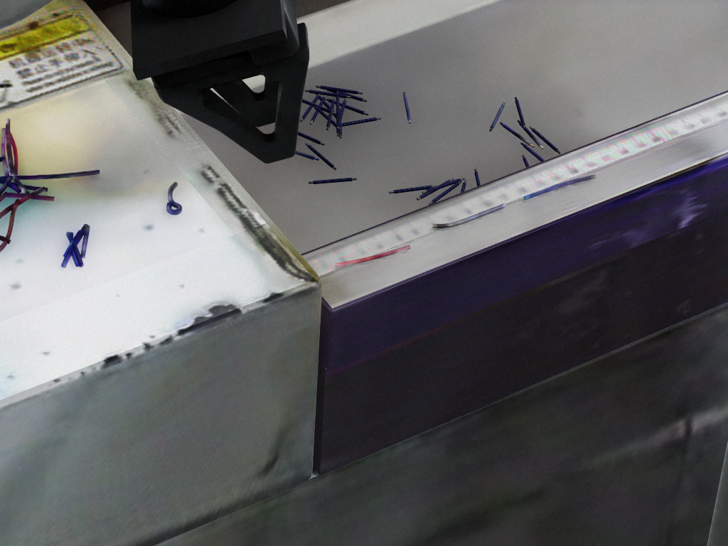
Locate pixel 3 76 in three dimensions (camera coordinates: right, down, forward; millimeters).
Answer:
(-174, -95, 1373)

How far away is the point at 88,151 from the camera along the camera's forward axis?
4.386 feet

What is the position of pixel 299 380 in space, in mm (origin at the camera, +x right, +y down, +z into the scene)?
(-30, 50, 1313)

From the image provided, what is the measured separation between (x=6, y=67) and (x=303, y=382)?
0.717 feet

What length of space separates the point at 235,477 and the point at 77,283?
130 millimetres

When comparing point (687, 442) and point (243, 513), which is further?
point (687, 442)

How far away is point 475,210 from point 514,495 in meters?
0.19

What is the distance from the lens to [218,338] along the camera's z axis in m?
1.26

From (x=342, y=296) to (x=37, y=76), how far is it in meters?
0.20

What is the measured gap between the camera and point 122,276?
4.188 ft

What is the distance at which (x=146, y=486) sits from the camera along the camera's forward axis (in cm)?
130.2

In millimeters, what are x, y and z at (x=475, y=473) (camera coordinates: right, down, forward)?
(57, 102, 1441)

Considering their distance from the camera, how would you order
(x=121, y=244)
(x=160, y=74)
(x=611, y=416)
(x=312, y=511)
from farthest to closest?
(x=611, y=416) > (x=312, y=511) > (x=121, y=244) > (x=160, y=74)

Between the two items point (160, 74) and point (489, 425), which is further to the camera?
point (489, 425)

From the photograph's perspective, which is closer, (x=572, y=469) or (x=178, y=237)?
(x=178, y=237)

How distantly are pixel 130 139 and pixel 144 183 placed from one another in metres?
0.03

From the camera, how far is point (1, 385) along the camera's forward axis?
1224 millimetres

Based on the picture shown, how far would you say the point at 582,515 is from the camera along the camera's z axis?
152.1 centimetres

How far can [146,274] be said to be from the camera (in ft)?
4.19

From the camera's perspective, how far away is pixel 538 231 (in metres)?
1.34

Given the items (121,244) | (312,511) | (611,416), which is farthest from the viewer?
(611,416)

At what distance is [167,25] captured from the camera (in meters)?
1.19

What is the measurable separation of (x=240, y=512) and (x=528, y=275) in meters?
0.18
